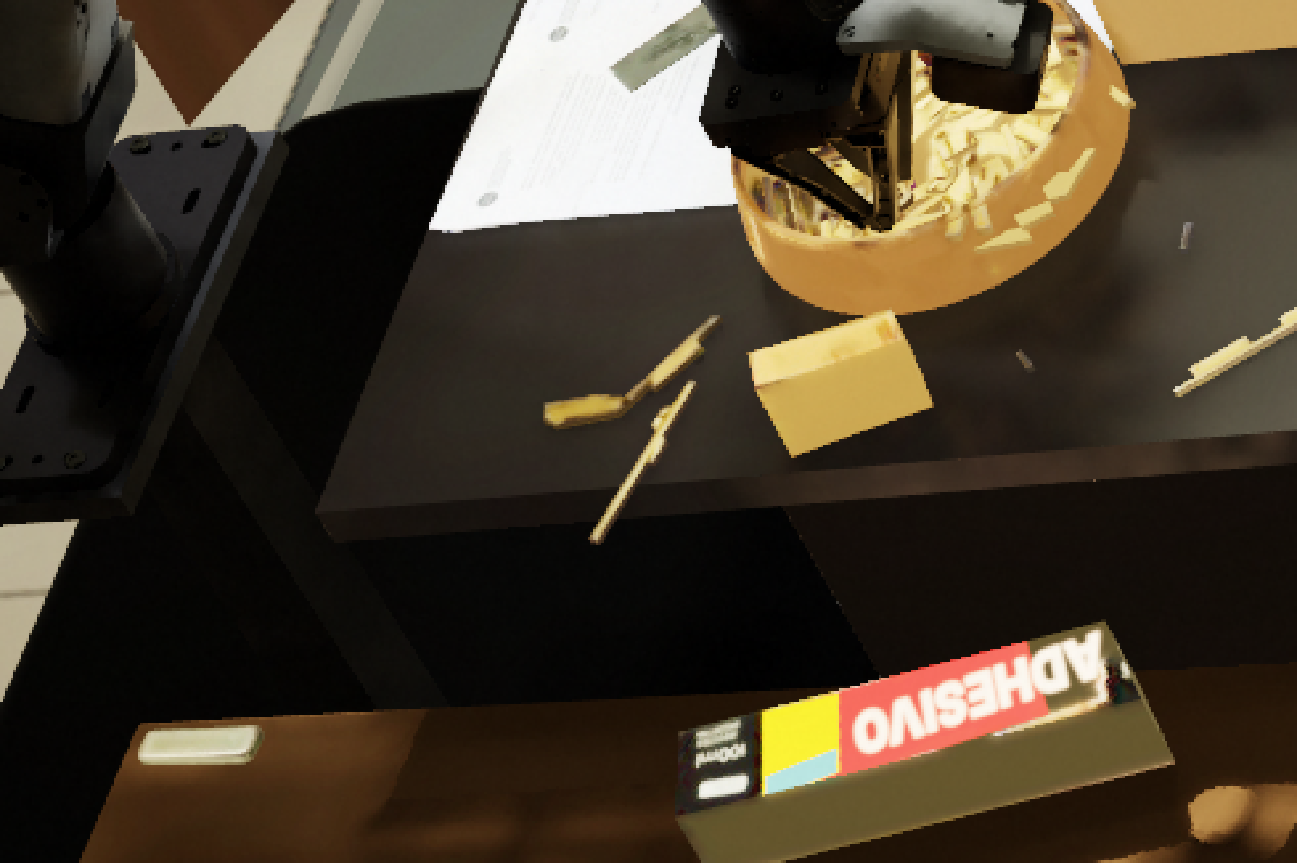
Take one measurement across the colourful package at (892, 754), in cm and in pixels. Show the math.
Real size ≈ 19.1 cm
Endpoints: (675, 809), (1142, 691)
Size in the image = √((1142 - 675)² + (809 - 691)²) = 482 px
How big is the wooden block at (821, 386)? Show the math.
Real size ≈ 6.2 cm
Endpoints: (765, 407), (913, 354)
Size in the image = √((913 - 765)² + (407 - 354)²) = 157 px
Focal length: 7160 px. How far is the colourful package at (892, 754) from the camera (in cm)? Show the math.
Distance from the camera = focal length · real size / size in the image = 7160 · 19.1 / 482 = 283.7 cm
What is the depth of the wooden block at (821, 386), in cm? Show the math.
Distance from the camera = focal length · real size / size in the image = 7160 · 6.2 / 157 = 282.8 cm
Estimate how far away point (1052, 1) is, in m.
2.858
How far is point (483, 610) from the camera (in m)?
3.280
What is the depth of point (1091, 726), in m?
2.715
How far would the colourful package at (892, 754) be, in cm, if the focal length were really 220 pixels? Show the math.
Distance from the camera = focal length · real size / size in the image = 220 · 19.1 / 482 = 8.7 cm
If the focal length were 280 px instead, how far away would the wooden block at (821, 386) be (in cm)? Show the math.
Distance from the camera = focal length · real size / size in the image = 280 · 6.2 / 157 = 11.1 cm
